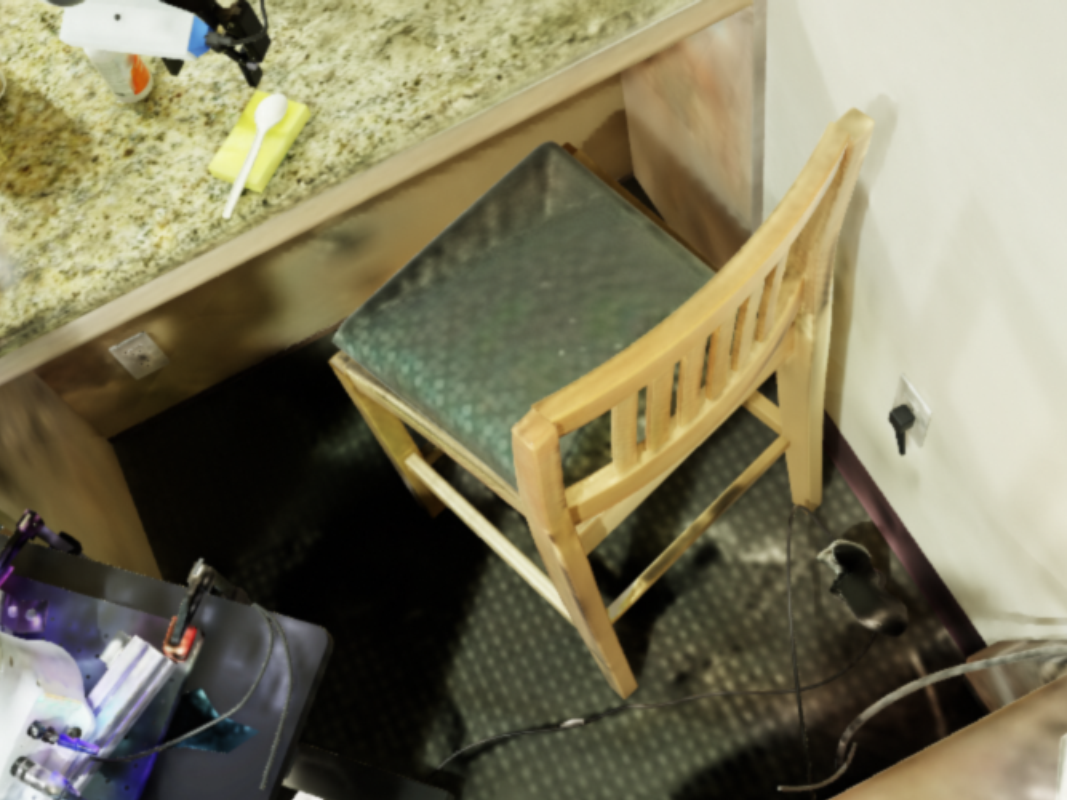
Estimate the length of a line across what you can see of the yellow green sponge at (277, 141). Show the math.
Actual size ≈ 11.5 cm
Opposite edges: (248, 188), (301, 104)
Apparent size = √((301 − 248)² + (188 − 104)²) = 99 px
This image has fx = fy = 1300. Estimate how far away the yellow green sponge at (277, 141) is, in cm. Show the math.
Depth = focal length × actual size / apparent size = 1300 × 11.5 / 99 = 151.0 cm
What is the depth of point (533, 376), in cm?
166.7
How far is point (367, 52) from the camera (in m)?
1.509
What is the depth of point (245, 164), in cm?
144.7
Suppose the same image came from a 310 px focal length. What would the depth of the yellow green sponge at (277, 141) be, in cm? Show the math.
Depth = focal length × actual size / apparent size = 310 × 11.5 / 99 = 36.0 cm
